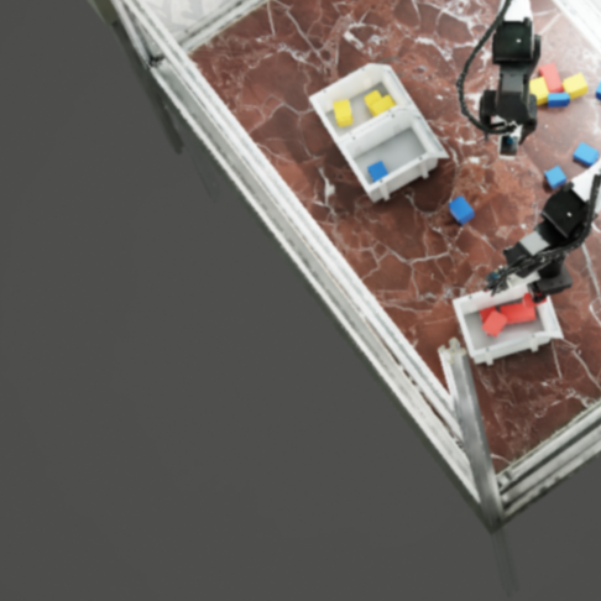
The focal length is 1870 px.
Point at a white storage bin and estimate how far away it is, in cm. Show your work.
Location: (388, 142)
Edge pixels: (377, 122), (411, 181)
Apparent span = sqrt((411 - 377)**2 + (181 - 122)**2) = 68 px
True span ~ 13.5 cm
Distance from the camera = focal length * true span / apparent span = 1870 * 13.5 / 68 = 371.2 cm
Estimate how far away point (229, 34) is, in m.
3.875
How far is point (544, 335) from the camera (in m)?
3.487
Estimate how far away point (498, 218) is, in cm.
366.1
